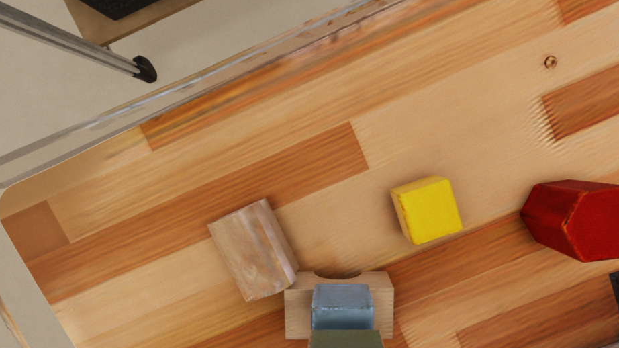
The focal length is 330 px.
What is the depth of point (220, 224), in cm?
17.8
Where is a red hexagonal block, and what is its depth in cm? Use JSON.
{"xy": [569, 229], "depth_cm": 16.6}
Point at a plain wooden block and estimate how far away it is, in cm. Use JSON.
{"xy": [256, 263], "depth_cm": 17.9}
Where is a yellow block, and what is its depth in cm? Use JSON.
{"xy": [433, 216], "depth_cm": 17.6}
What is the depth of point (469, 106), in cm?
19.7
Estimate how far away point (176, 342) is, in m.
0.22
